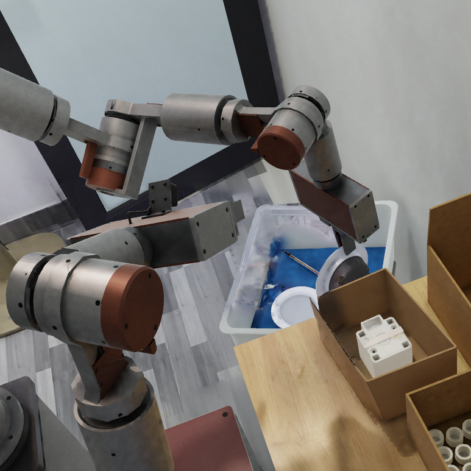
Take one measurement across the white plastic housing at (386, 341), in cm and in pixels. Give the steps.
Real size: about 7.1 cm
Endpoints: (359, 352), (405, 334)
Size in the image = sqrt((405 - 359)^2 + (352 - 334)^2) = 49 px
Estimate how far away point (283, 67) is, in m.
2.247
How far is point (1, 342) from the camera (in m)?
2.229
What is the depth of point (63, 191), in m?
2.189
